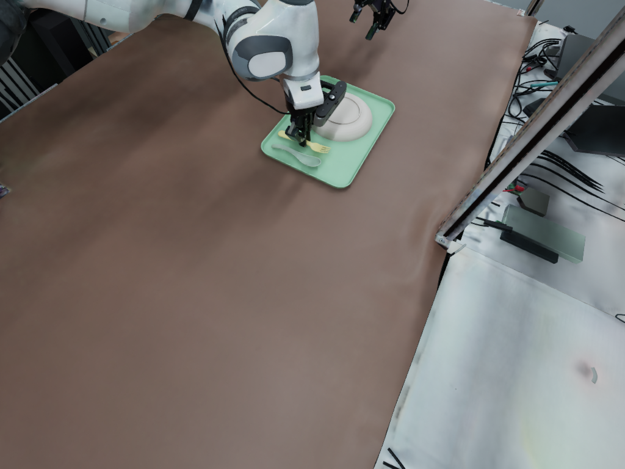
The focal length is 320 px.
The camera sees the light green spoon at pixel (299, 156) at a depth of 34 inches.
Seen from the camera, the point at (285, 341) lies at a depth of 25 inches.
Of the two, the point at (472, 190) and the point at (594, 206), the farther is the point at (594, 206).
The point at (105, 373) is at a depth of 23 inches.
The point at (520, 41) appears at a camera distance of 47 inches.
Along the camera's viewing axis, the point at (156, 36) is 42 inches out.
